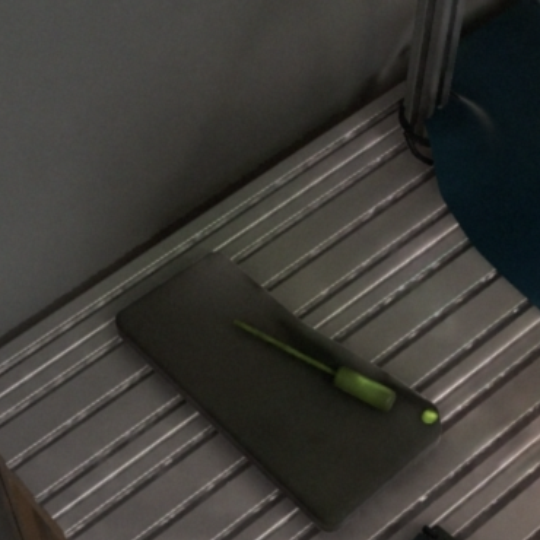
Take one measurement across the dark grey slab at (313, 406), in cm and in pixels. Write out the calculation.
Physical span ≈ 26.5 cm
Opposite edges: (176, 274), (393, 483)
Span in the image = √((393 − 176)² + (483 − 274)²) = 301 px
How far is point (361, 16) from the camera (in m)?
1.323
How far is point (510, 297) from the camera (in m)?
1.270
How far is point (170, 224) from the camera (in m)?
1.336
